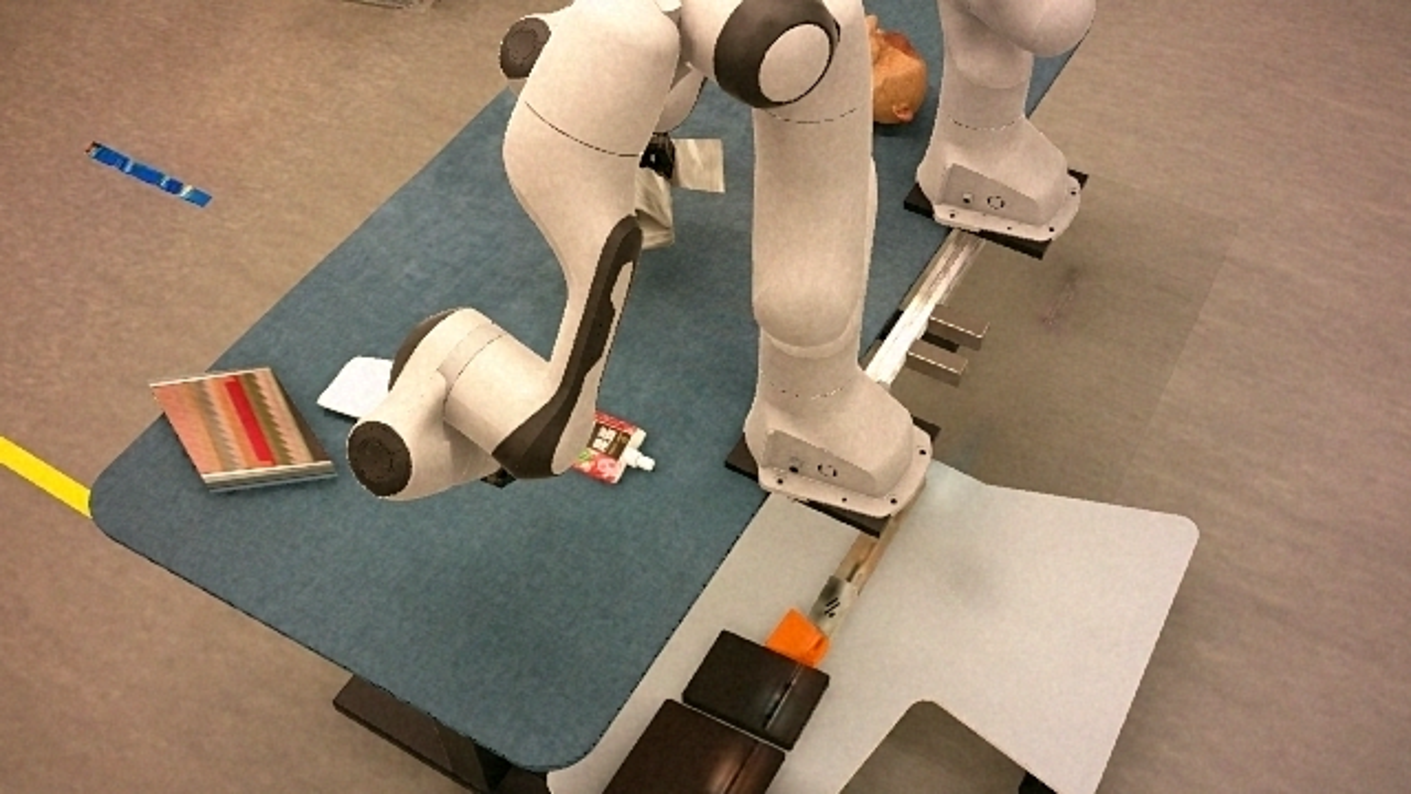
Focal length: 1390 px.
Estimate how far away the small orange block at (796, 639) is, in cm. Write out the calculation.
Real size: about 8.2 cm
Edge pixels: (778, 626), (822, 659)
Size in the image = sqrt((822 - 778)^2 + (659 - 626)^2) = 55 px
Distance = focal length * real size / size in the image = 1390 * 8.2 / 55 = 207.2 cm
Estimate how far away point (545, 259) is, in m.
1.864
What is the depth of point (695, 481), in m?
1.635
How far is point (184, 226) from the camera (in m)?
2.968
